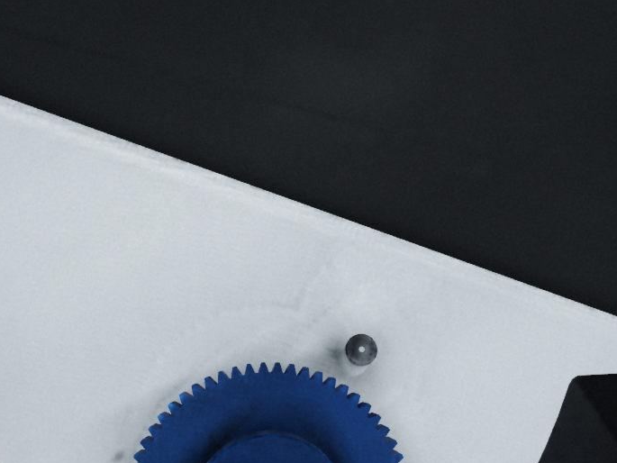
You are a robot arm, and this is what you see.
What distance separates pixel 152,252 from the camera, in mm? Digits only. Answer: 210
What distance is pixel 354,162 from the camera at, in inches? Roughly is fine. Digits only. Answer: 9
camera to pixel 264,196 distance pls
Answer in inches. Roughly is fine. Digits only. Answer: 9
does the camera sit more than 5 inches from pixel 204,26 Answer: yes
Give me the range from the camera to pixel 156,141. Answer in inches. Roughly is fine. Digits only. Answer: 9
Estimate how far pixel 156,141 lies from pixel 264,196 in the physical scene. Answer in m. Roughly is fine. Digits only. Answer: 0.04
